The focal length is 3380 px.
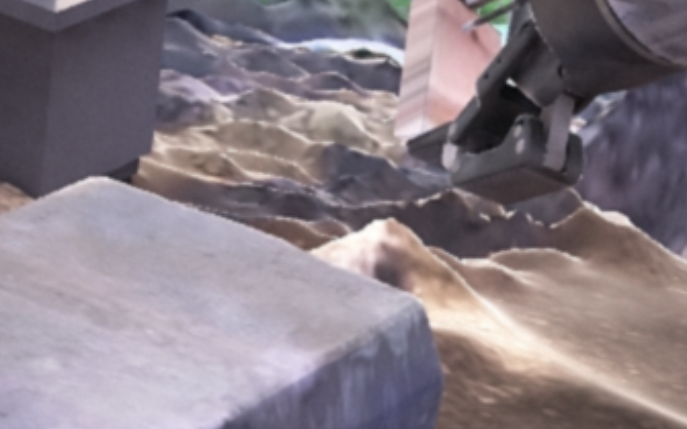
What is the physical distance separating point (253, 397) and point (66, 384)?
0.082 metres

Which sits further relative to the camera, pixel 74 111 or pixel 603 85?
pixel 74 111

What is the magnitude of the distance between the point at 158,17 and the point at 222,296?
0.573m

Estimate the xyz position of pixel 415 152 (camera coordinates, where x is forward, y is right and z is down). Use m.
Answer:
(1.406, 0.030, -0.026)

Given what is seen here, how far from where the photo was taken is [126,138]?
6.771 ft

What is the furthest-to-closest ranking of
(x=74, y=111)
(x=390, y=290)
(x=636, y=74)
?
(x=74, y=111)
(x=390, y=290)
(x=636, y=74)

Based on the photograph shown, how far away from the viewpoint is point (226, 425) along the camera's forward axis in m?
1.399

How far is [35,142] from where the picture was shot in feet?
6.537

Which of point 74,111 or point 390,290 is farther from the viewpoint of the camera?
point 74,111

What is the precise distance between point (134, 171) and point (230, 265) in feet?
1.852

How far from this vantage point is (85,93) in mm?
2008

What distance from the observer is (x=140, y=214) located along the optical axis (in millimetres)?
1567

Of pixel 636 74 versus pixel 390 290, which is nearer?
pixel 636 74

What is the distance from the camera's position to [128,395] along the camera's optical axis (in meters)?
1.394

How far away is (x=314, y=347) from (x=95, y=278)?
0.103 metres

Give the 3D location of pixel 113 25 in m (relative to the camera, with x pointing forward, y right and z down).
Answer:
(2.011, -0.136, -0.112)

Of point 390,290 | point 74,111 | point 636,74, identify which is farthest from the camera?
point 74,111

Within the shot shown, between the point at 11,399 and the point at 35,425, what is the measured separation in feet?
0.074

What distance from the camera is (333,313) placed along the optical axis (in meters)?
1.513

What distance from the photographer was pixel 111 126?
204.5 centimetres

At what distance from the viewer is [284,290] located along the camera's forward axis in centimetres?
152.5

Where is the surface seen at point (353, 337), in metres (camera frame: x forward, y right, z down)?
(1.493, 0.005, 0.054)

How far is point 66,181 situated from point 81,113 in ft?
0.139
